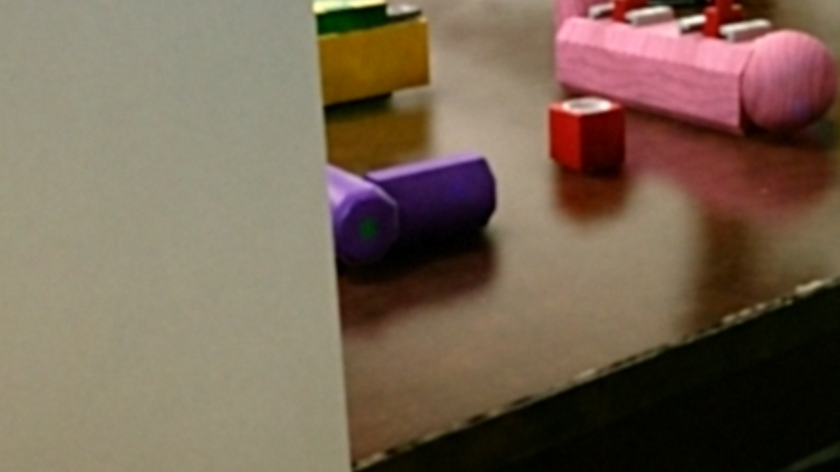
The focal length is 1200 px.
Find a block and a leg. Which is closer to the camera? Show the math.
Block: at (572, 123), depth ≈ 52.1 cm
Leg: at (699, 87), depth ≈ 57.4 cm
Comparison: 52.1 < 57.4
Closer to the camera: block
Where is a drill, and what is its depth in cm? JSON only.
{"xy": [382, 223], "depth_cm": 43.2}
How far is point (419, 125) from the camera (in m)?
0.629
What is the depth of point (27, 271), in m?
0.209
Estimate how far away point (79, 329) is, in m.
0.216
